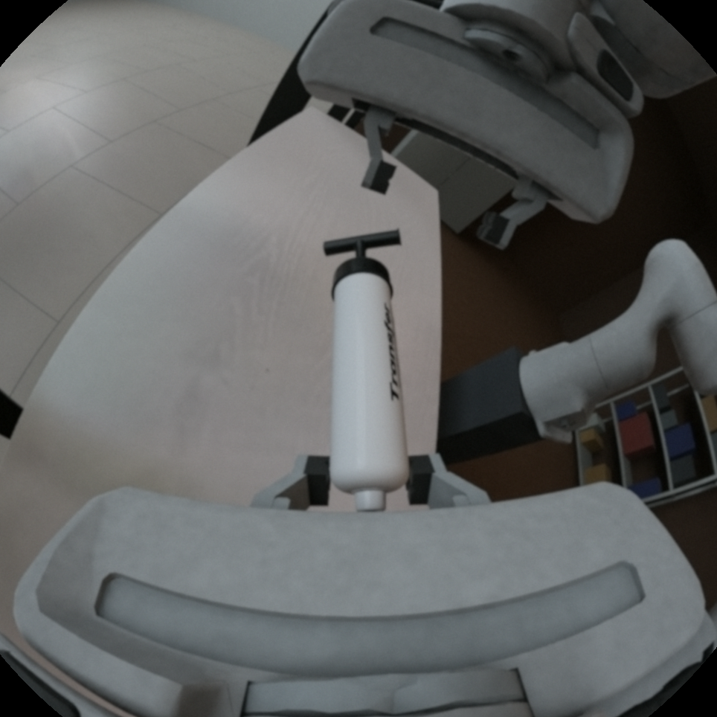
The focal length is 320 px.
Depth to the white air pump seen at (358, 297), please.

Estimated at 0.171 m.

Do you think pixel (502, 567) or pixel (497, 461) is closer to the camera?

It looks like pixel (502, 567) is nearer.

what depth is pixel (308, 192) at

Close to 0.501 m.

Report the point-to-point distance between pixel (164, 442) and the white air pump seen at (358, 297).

It comes to 0.215 m.

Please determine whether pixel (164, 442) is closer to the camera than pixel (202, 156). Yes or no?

Yes.

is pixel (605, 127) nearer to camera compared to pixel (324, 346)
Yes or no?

Yes.

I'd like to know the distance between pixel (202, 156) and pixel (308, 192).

roughly 1.481 m

